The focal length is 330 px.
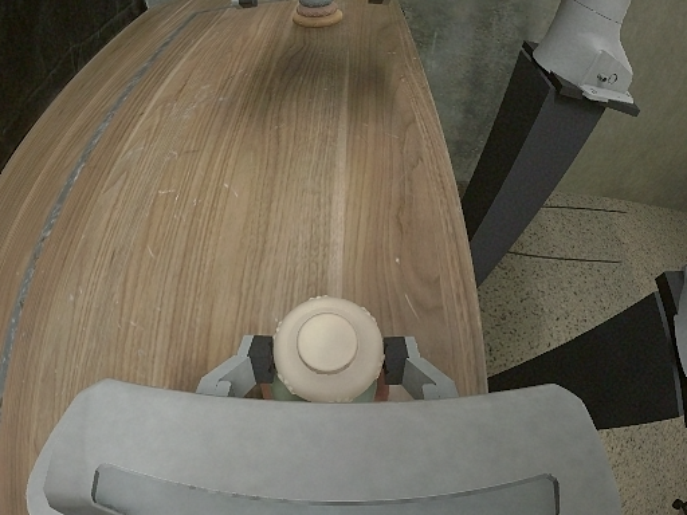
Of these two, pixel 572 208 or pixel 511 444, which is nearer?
pixel 511 444

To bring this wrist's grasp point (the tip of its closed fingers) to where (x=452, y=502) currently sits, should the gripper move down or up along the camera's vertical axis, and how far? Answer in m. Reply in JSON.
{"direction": "down", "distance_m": 0.026}

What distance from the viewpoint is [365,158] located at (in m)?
0.32

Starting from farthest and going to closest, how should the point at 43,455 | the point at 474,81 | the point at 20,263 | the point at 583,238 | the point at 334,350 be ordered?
1. the point at 583,238
2. the point at 474,81
3. the point at 20,263
4. the point at 334,350
5. the point at 43,455

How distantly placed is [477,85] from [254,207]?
1.07 m

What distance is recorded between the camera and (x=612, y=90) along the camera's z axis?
15.83 inches

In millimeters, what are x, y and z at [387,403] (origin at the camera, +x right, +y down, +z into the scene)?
(15, 50, 105)

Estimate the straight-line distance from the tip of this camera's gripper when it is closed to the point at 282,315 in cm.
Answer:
9.2

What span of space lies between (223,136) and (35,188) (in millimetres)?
311

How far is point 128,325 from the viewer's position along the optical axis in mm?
235

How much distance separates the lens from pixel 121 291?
0.818ft

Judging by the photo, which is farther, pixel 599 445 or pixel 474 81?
pixel 474 81

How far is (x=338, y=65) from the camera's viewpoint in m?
0.41

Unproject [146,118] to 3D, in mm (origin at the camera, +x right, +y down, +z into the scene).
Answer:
(-271, -191, 372)

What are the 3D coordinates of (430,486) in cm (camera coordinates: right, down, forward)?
(2.4, 6.4, 7.5)

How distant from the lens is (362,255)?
266 mm

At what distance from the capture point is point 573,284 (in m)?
1.18

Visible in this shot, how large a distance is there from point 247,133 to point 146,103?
8.21 inches

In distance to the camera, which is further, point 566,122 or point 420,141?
point 566,122

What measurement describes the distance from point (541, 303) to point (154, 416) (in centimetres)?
136.5

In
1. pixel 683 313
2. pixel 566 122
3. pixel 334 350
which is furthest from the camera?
pixel 566 122

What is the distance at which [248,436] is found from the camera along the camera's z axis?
9.0 cm

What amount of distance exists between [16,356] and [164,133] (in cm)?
31.5

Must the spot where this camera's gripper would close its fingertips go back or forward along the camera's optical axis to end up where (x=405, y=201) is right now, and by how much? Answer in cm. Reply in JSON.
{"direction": "forward", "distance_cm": 13.4}

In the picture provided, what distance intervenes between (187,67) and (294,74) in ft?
0.66

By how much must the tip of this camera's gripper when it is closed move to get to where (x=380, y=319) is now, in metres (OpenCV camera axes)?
(0.034, 0.003, 0.081)

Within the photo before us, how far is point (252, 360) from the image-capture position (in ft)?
0.45
